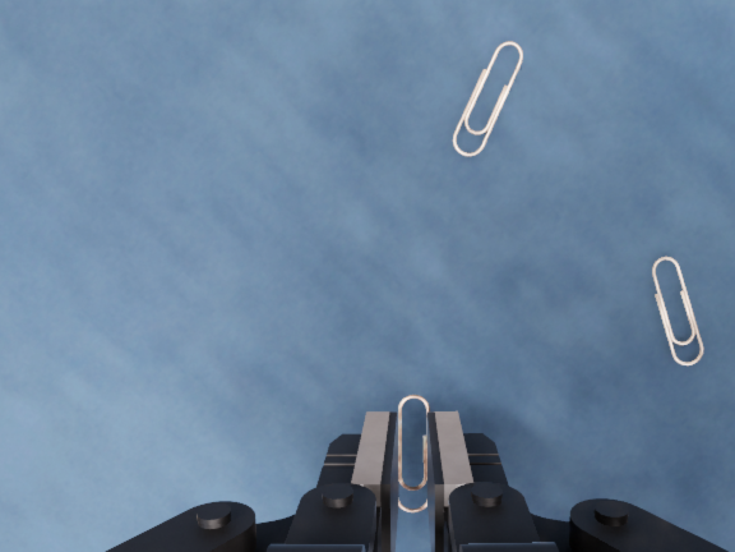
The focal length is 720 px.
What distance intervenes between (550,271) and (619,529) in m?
0.08

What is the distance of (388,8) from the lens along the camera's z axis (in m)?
0.16

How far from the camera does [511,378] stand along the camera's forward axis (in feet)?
0.57

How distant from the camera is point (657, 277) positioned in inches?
6.61

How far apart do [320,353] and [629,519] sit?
8.9 cm

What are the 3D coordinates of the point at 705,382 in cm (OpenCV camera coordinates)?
(8.3, 2.6, 17.2)

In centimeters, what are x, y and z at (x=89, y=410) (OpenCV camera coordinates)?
(-6.9, 3.3, 18.2)

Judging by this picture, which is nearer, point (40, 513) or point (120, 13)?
point (120, 13)

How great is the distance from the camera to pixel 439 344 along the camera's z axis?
174mm

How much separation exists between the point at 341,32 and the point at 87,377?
103mm

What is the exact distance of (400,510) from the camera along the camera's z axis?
0.18 metres

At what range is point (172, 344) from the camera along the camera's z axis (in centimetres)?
17.7

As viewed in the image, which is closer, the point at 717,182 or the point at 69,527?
the point at 717,182

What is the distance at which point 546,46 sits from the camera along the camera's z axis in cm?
16.0

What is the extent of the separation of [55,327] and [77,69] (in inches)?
2.41

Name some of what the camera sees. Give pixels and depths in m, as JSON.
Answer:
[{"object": "paper clip", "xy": [484, 72], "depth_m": 0.160}]

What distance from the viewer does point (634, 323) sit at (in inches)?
6.70

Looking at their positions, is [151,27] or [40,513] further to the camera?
[40,513]
